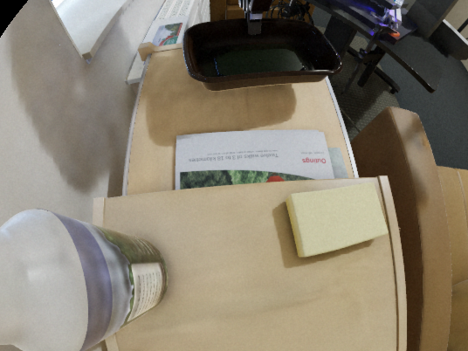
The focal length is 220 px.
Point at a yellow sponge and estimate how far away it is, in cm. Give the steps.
Location: (326, 216)
Edge pixels: (330, 189), (344, 247)
Apparent span = sqrt((344 - 330)^2 + (247 - 189)^2) = 60 px
Physical span ≈ 6.5 cm
Depth = focal length * physical span / apparent span = 220 * 6.5 / 60 = 23.8 cm
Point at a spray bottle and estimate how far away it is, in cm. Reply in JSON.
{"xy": [73, 302], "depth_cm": 6.2}
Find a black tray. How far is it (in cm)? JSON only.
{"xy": [229, 43], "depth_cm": 27.9}
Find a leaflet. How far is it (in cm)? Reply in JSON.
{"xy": [340, 172], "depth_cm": 30.7}
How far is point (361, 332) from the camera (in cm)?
22.4
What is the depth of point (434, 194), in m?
0.332
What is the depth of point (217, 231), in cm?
22.8
